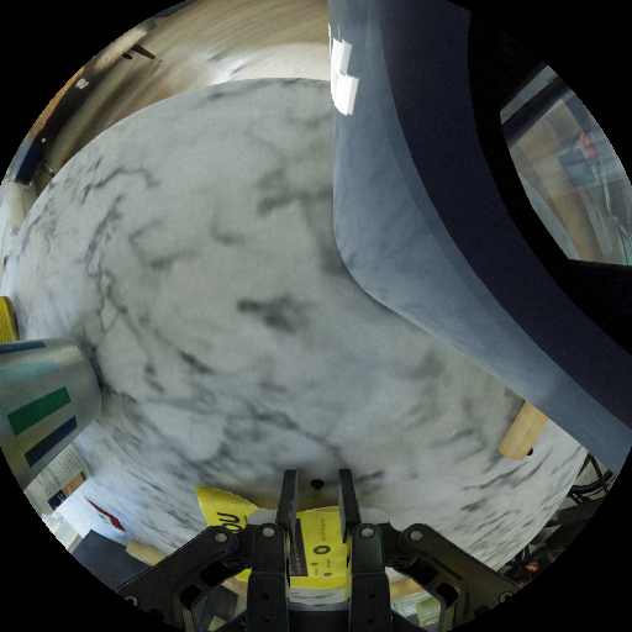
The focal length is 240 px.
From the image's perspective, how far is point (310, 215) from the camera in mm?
94

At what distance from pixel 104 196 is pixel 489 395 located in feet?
0.857

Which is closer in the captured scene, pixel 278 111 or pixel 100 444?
pixel 278 111

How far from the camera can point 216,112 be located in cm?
8.6

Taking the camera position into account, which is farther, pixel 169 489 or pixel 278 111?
pixel 169 489

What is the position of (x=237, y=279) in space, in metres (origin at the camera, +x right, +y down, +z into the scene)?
(-0.034, -0.016, 0.097)

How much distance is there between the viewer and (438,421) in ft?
0.350

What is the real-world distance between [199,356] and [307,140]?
0.115m

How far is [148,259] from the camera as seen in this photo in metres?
0.096

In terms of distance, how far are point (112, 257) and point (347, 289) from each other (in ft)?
0.425

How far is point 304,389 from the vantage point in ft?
0.340

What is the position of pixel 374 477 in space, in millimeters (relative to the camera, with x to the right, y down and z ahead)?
(34, 93, 111)

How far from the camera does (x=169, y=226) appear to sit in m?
0.094

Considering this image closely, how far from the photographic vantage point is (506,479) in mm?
117

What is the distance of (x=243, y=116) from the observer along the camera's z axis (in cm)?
8.7

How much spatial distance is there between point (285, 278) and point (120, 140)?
0.506 feet
